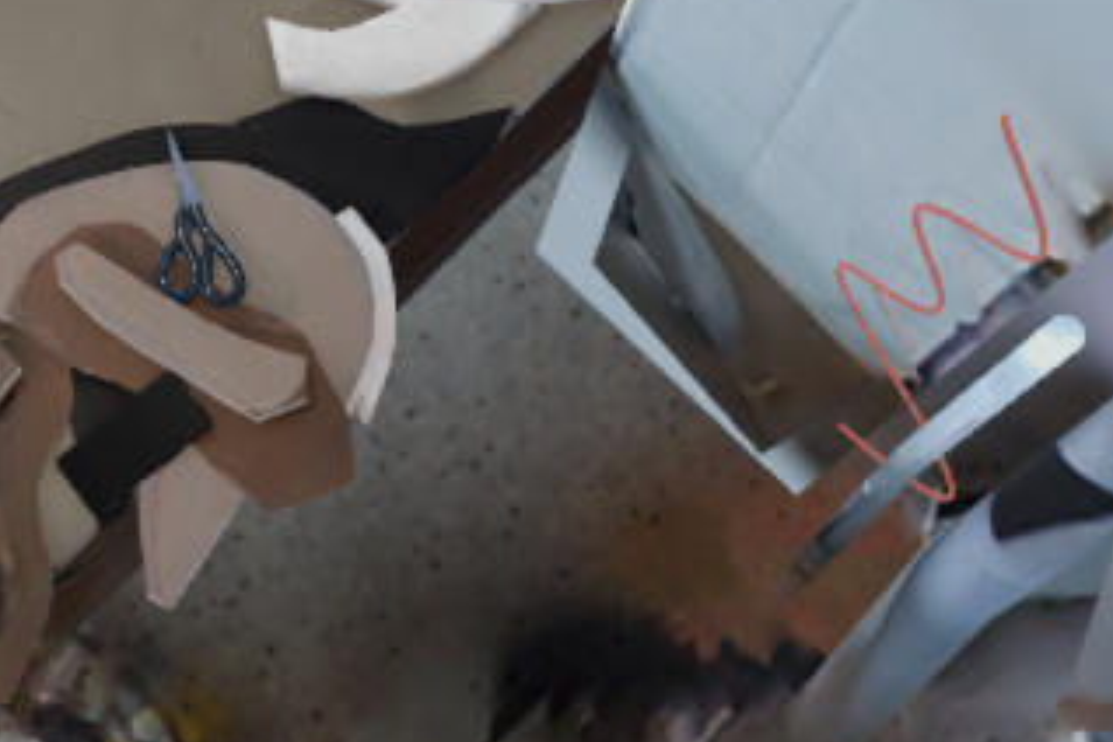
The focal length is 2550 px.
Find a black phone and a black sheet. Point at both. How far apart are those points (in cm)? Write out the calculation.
Black phone: pixel (155, 428), depth: about 277.7 cm
Black sheet: pixel (397, 176), depth: about 292.4 cm
Gap across the image: about 37.3 cm
Depth gap = 292.4 - 277.7 = 14.7 cm
Straight-line distance = sqrt(gap across the image^2 + depth gap^2) = sqrt(37.3^2 + 14.7^2) = 40.1 cm
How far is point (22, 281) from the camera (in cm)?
280.3
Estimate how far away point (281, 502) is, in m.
2.785
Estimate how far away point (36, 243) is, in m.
2.823
